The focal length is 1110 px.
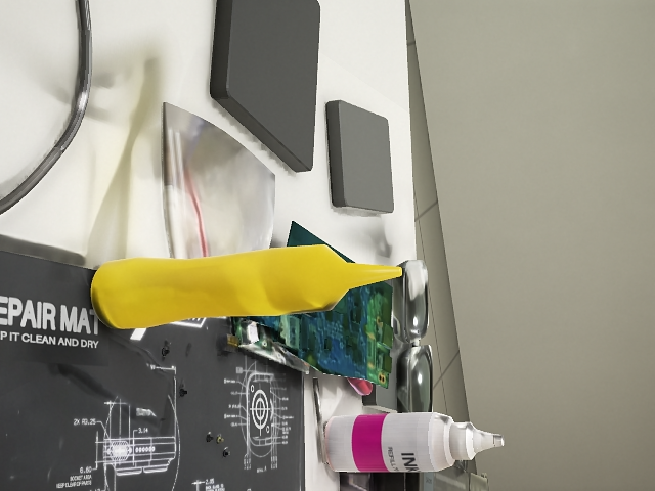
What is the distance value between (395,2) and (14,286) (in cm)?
63.4

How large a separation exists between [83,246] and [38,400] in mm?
81

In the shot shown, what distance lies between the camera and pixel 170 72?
0.620 metres

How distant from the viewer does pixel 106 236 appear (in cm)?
54.8

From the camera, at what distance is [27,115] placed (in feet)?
1.625

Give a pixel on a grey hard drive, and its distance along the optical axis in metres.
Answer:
(350,125), 0.851 metres

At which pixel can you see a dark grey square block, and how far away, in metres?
(282,33), 0.739 metres

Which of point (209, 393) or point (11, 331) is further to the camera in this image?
point (209, 393)

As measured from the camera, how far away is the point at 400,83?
3.356 ft

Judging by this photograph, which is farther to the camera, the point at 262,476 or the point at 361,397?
the point at 361,397

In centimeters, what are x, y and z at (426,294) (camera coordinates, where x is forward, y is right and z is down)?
(96.4, 8.5, 4.2)

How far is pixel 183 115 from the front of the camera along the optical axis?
24.45 inches

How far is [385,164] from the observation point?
92.2 cm

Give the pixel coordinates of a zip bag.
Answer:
(211,190)

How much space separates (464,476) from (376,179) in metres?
0.252

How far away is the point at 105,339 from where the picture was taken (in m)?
0.536

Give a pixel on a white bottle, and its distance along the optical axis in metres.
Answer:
(441,446), 0.750 metres

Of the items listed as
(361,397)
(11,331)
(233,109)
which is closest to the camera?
(11,331)

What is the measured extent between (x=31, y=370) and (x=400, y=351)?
48.2 centimetres

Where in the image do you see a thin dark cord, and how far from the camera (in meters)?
(67,137), 0.513 meters

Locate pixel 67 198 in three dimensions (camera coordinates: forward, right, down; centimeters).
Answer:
(51.9, -12.1, -2.2)

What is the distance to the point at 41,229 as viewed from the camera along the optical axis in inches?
19.63

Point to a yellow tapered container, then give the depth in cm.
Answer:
(297, 268), 48.5 cm
